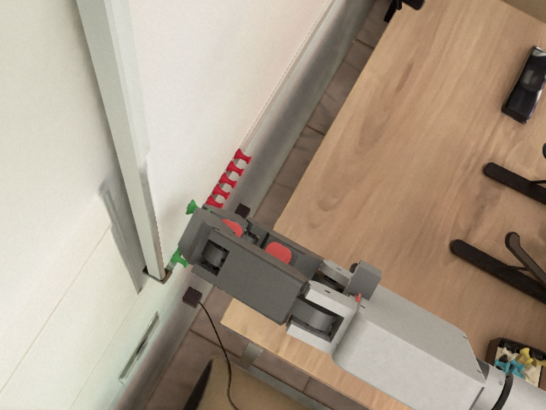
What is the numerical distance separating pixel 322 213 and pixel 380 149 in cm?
15.7

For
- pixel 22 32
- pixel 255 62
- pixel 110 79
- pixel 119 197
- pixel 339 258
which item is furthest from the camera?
pixel 339 258

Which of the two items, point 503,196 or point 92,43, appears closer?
point 92,43

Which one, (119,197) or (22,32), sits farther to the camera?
(119,197)

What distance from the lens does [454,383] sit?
1.687 ft

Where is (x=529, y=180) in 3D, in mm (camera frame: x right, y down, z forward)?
(443, -42, 1173)

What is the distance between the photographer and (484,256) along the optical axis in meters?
1.118

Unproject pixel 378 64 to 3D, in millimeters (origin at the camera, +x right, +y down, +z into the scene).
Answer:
(191, -254, 1229)

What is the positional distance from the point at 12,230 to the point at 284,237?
0.342 meters

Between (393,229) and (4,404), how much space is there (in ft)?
2.385

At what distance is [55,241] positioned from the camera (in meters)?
0.463

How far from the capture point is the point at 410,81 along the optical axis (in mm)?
1225

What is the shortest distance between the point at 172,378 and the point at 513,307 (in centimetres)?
94.4

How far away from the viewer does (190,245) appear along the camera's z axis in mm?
587

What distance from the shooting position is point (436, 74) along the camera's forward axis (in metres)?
1.236

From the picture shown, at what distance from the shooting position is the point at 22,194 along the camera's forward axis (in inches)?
14.75

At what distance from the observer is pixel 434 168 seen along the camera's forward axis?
46.23 inches
